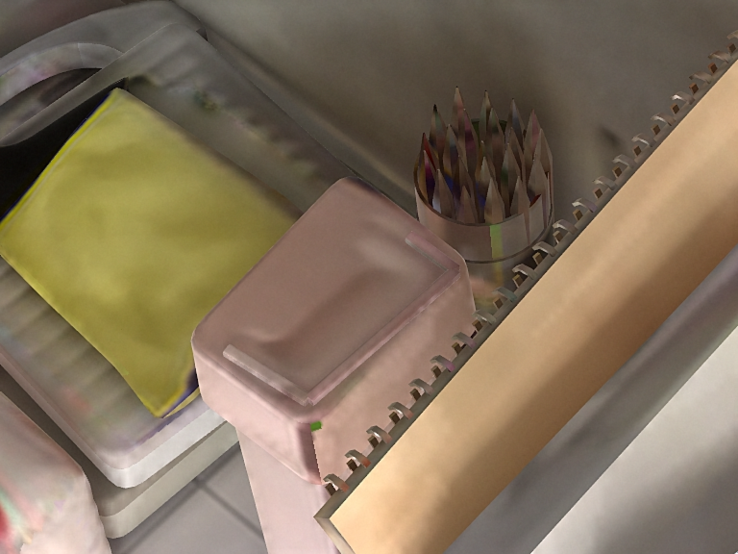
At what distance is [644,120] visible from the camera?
887 mm

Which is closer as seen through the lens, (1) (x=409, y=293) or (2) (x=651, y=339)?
(2) (x=651, y=339)

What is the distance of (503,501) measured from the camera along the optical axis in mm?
673

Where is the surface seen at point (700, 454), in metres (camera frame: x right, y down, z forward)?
(0.081, 0.043, 0.679)

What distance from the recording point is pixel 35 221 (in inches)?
40.11

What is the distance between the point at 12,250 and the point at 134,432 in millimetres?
89

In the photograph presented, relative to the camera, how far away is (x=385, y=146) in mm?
1043

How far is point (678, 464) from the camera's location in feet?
2.21

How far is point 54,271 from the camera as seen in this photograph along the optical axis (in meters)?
1.01

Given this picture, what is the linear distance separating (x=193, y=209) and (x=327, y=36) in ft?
0.26

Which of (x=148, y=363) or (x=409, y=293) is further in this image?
(x=148, y=363)

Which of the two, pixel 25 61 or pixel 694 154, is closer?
pixel 694 154

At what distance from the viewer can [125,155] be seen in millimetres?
1019

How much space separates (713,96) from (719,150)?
0.047ft

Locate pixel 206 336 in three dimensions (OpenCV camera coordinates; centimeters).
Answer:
(-5.0, 1.8, 85.2)

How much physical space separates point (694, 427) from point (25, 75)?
48.3 cm

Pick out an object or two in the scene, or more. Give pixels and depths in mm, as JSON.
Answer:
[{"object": "pointed brownish spikes", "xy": [466, 184], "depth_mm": 893}]

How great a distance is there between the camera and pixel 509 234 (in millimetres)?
896
